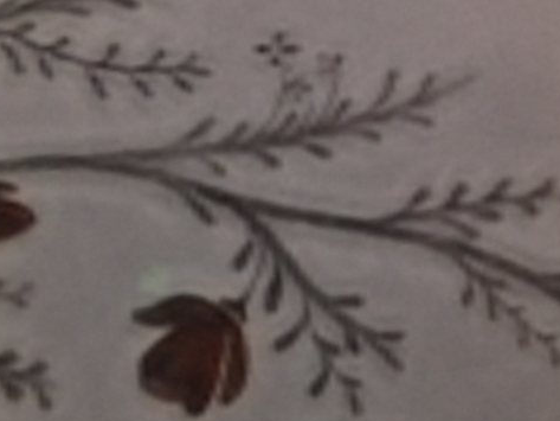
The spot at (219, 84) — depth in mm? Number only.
124
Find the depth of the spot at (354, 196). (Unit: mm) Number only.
122
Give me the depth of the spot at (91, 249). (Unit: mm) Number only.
122
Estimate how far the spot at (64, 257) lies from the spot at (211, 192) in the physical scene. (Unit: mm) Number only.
16
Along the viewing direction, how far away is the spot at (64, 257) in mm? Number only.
122
